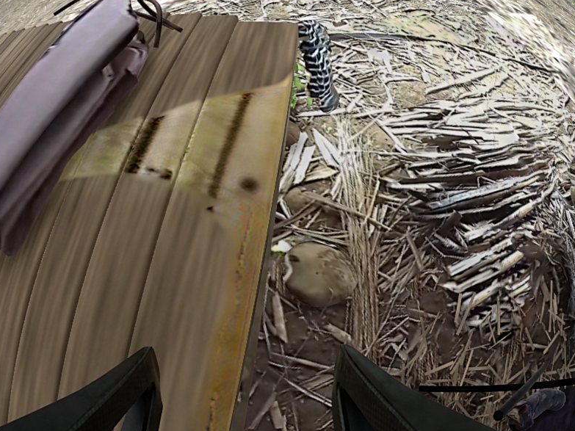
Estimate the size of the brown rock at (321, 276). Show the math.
Actual span ≈ 17.7 cm
Opposite edges: (292, 247), (344, 299)
Span in the image = √((344 - 292)² + (299 - 247)²) = 74 px
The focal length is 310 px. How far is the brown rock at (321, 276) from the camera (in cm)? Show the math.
Distance from the camera = focal length × actual span / span in the image = 310 × 17.7 / 74 = 74.1 cm
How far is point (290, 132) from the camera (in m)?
0.845
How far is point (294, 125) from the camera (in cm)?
86.0
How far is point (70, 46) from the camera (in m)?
0.164
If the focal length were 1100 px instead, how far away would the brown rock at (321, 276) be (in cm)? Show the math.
Distance from the camera = focal length × actual span / span in the image = 1100 × 17.7 / 74 = 263.1 cm
